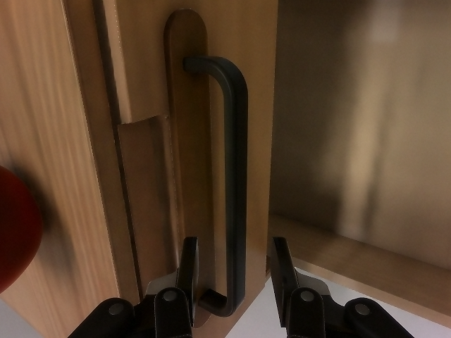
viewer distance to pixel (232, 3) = 7.6 in.
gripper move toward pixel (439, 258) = 8.5 in right, 4.3 in down, 5.3 in forward.
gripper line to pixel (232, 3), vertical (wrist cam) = 4.7 in up.
